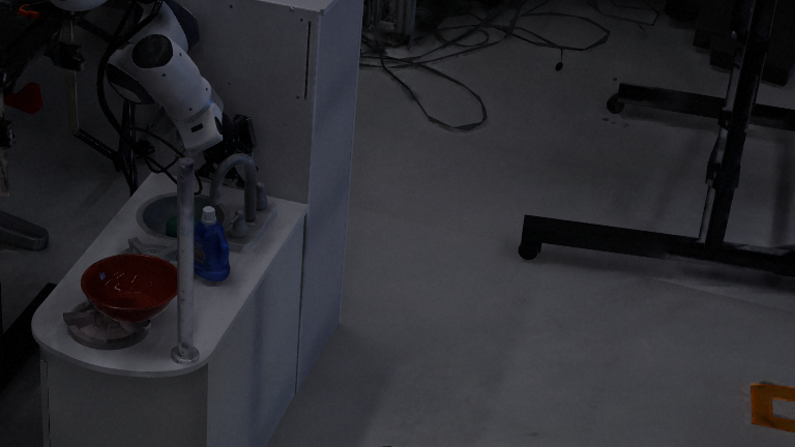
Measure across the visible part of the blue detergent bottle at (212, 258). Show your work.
Actual size ≈ 9.9 cm
Endpoints: (212, 224), (212, 281)
Size in pixels = 281 − 224 = 57 px
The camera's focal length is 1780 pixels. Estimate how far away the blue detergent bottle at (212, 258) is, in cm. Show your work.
Distance from the camera = focal length × actual size / size in pixels = 1780 × 9.9 / 57 = 309.2 cm
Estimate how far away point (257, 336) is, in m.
3.070
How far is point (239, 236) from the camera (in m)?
3.050
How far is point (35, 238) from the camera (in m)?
3.768
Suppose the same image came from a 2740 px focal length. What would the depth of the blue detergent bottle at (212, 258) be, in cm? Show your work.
Distance from the camera = focal length × actual size / size in pixels = 2740 × 9.9 / 57 = 475.9 cm
